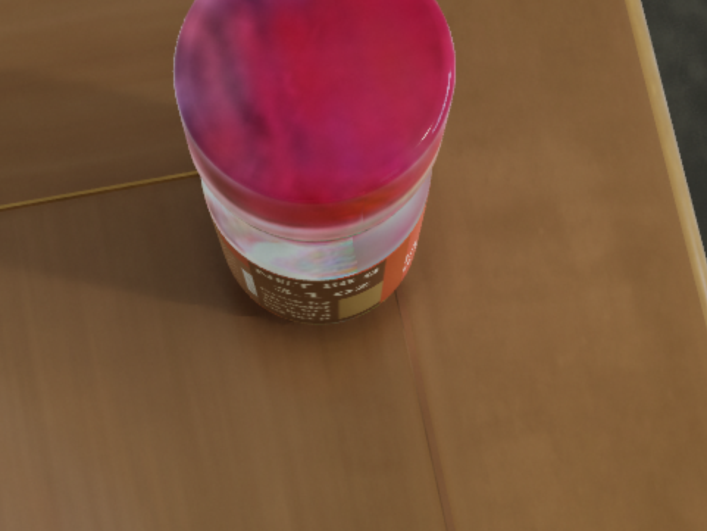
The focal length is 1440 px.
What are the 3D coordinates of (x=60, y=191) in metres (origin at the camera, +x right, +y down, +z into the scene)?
(-0.082, -0.021, 0.399)

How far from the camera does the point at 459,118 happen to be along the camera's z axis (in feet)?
1.335

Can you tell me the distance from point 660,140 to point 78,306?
167 mm

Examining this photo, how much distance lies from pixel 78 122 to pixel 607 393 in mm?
164

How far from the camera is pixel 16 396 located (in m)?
0.386

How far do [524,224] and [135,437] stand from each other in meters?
0.121

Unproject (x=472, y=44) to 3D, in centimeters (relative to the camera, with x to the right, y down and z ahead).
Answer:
(3.3, -6.2, 41.2)

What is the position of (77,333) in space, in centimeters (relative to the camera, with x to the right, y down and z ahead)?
(-7.6, 1.8, 39.1)

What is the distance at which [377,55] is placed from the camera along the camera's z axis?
269 millimetres

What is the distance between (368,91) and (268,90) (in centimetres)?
1.8

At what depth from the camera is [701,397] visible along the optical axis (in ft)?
1.284

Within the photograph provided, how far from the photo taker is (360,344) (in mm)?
392

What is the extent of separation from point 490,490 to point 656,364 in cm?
5.7

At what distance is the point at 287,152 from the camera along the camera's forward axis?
265 millimetres

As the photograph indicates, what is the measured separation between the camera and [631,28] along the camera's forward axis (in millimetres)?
414

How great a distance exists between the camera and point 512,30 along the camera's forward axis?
0.413 metres

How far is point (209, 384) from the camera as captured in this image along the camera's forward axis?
38.8cm

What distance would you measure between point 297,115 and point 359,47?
0.057 feet
